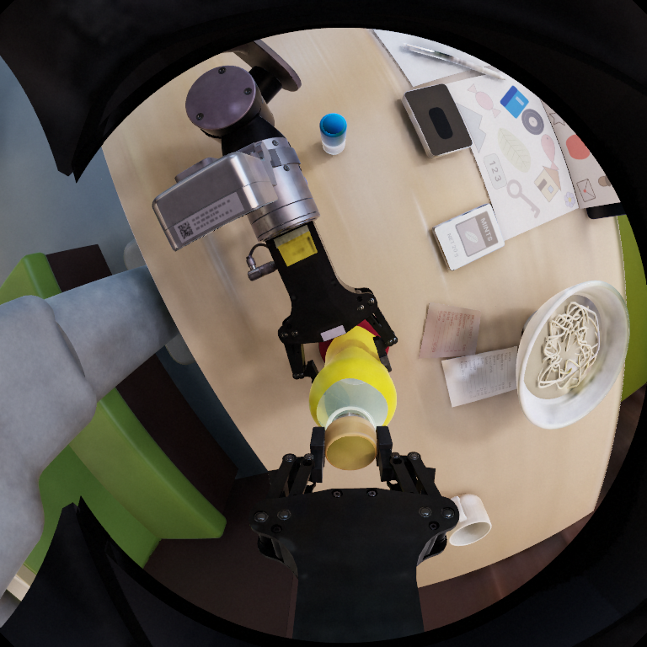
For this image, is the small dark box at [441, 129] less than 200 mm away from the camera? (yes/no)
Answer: no
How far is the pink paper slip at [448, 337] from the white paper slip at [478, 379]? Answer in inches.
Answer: Around 3.5 in, point to point.
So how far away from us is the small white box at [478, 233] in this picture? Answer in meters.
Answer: Its depth is about 0.337 m.
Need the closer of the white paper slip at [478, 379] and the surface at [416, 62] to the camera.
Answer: Closer: the surface at [416, 62]
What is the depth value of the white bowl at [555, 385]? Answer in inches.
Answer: The camera is 13.5 in from the white bowl at [555, 385].
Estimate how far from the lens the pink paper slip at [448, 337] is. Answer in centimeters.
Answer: Close to 39.0 cm.
